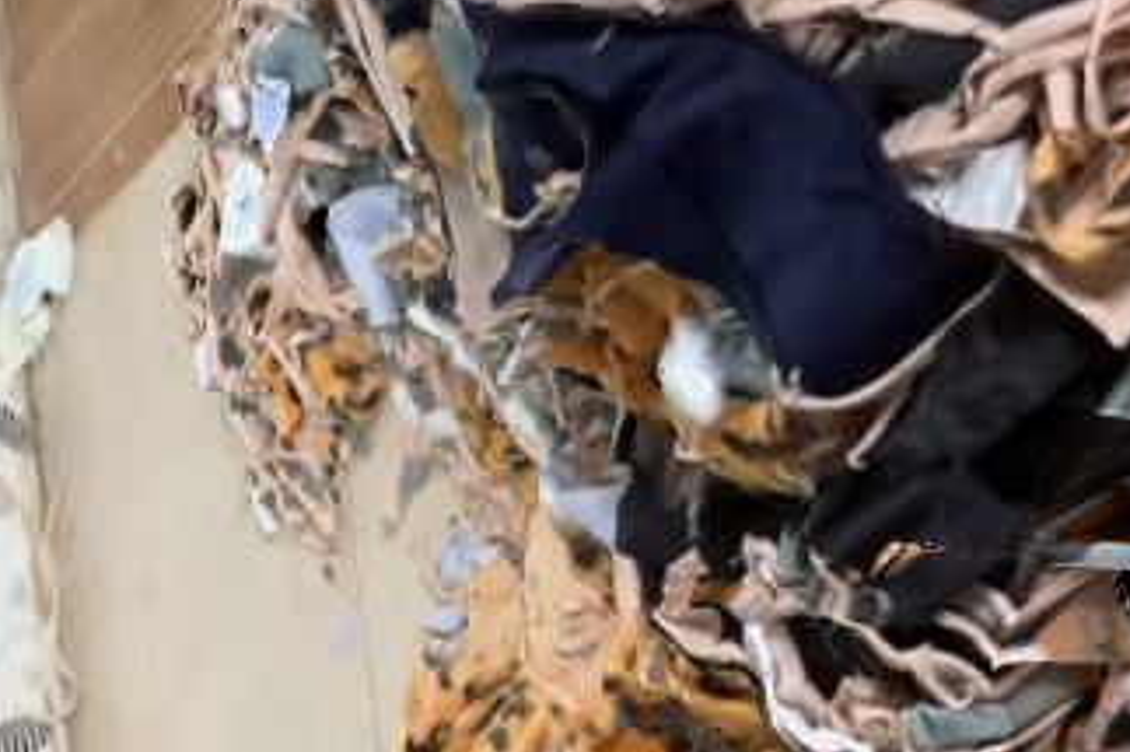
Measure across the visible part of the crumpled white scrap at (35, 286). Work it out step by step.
Actual size ≈ 7.7 cm
Opposite edges: (22, 335), (52, 224)
Size in the image = √((52 - 22)² + (335 - 224)²) = 115 px
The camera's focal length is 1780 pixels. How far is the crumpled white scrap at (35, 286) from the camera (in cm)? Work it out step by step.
Distance from the camera = focal length × actual size / size in the image = 1780 × 7.7 / 115 = 119.2 cm
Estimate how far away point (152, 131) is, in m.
1.08
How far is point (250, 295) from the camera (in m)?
0.92
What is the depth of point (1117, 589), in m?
0.56
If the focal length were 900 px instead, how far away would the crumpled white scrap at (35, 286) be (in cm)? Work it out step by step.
Distance from the camera = focal length × actual size / size in the image = 900 × 7.7 / 115 = 60.3 cm
